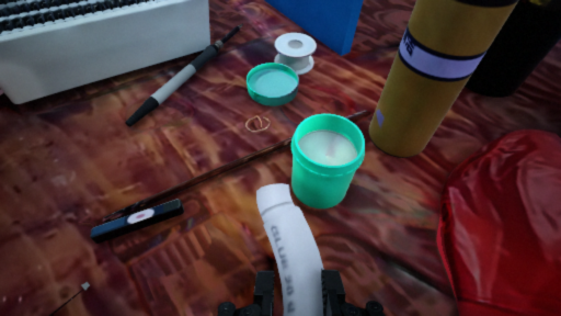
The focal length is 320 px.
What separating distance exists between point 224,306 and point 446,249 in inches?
9.17

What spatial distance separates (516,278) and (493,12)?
7.64 inches

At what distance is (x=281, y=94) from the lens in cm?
39.5

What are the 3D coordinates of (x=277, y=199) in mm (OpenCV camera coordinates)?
(-2, 24, 188)

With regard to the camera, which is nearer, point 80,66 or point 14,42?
point 14,42

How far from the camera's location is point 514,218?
0.266 meters

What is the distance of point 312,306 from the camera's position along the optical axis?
15.3 cm

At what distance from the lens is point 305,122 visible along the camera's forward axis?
0.281 meters

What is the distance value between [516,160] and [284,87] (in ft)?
0.838

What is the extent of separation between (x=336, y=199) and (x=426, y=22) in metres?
0.163

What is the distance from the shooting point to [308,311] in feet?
0.498

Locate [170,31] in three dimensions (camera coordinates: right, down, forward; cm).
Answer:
(-13.7, -15.7, 39.7)

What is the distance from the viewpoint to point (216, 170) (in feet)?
1.060

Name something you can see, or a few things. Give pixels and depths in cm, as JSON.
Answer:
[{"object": "white spool", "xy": [294, 55], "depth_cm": 41.0}, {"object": "small white tube", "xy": [298, 262], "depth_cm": 16.6}, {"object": "yellow spray can", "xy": [433, 40], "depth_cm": 24.3}, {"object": "long dark brush", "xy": [123, 214], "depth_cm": 29.2}, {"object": "green cup", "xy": [342, 146], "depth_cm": 29.3}, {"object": "green lid", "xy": [281, 80], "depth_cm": 41.1}]

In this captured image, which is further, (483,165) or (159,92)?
(159,92)

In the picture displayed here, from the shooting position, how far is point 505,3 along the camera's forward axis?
0.698 feet

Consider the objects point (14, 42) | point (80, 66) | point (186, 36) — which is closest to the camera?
point (14, 42)

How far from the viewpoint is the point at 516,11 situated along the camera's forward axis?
0.338m
